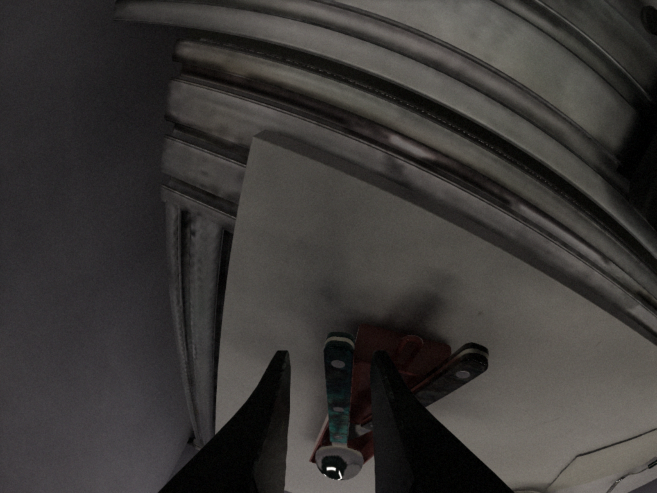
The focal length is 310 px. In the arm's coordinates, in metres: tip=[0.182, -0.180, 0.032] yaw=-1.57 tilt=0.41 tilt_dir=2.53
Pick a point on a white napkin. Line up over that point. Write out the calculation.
White napkin: pixel (589, 469)
Where the gripper would land: (334, 366)
Gap right in the image ≈ 0.357 m
Gap up in the image ≈ -0.272 m
Image right, in the arm's axes = (cos(yaw), sin(yaw)) = (cos(-1.57), sin(-1.57)) = (0.001, -1.000)
Image up, in the arm's axes = (-sin(yaw), cos(yaw)) = (1.000, 0.001)
Move = gap right × image right + gap up × image up = 0.357 × (0.001, -1.000) + (-0.272) × (1.000, 0.001) = (-0.272, -0.357) m
Target = tip + move = (0.182, -0.180) + (-0.272, -0.357) = (-0.090, -0.537) m
Length of the move = √((-0.272)² + (-0.357)²) = 0.449 m
Lined up to begin with (within 0.02 m)? 0.449 ≥ 0.02, so no
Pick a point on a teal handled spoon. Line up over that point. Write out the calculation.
Teal handled spoon: pixel (335, 454)
Where the gripper would land: (334, 366)
Gap right in the image ≈ 0.000 m
Gap up in the image ≈ -0.170 m
Image right, in the arm's axes = (cos(yaw), sin(yaw)) = (cos(-1.57), sin(-1.57)) = (0.001, -1.000)
Image up, in the arm's axes = (-sin(yaw), cos(yaw)) = (1.000, 0.001)
Move = gap right × image right + gap up × image up = 0.000 × (0.001, -1.000) + (-0.170) × (1.000, 0.001) = (-0.170, 0.000) m
Target = tip + move = (0.182, -0.180) + (-0.170, 0.000) = (0.012, -0.180) m
Length of the move = √((-0.170)² + 0.000²) = 0.170 m
Lined up to begin with (within 0.02 m)? 0.170 ≥ 0.02, so no
